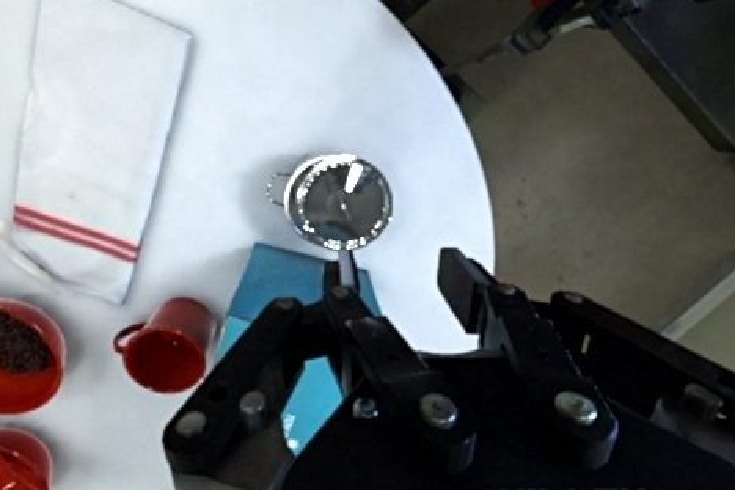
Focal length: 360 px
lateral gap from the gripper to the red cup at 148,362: left by 24.2 centimeters
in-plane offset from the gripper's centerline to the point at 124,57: left by 23.2 centimeters and up by 11.1 centimeters
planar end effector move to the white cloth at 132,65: left by 22.5 centimeters and up by 10.4 centimeters
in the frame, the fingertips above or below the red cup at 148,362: above
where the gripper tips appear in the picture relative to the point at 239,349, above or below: above
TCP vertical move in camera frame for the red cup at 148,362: down
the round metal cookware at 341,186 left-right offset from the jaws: left by 1.1 centimeters
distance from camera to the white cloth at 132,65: 37.0 centimeters
